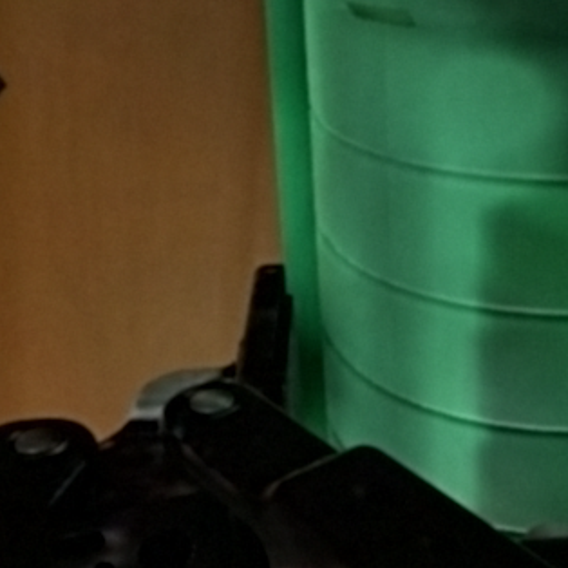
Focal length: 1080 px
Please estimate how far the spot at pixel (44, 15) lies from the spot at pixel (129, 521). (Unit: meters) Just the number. 0.157
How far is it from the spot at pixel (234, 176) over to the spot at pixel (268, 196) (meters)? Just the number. 0.010
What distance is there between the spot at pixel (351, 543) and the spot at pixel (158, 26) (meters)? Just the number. 0.175
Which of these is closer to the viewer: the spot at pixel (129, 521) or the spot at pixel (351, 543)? spot at pixel (351, 543)
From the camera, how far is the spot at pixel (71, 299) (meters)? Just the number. 0.272
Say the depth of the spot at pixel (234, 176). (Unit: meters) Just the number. 0.257
